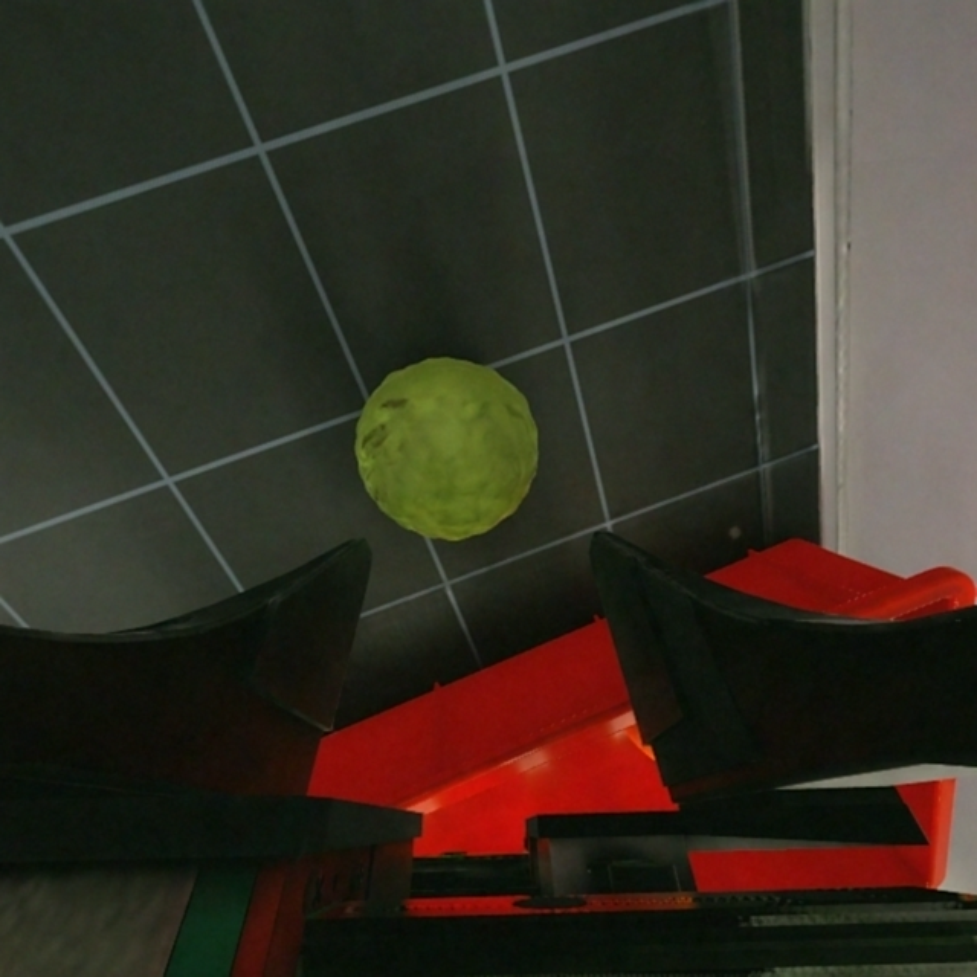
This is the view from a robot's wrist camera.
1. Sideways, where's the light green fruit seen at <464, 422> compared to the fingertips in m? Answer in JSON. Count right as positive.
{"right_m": -0.005}
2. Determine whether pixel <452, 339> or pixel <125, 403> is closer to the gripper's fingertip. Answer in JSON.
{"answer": "pixel <452, 339>"}
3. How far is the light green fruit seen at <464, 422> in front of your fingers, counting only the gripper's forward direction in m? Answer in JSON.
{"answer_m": 0.023}
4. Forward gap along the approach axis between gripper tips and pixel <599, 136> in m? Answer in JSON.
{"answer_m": 0.148}
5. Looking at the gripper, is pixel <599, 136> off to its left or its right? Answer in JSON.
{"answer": "right"}
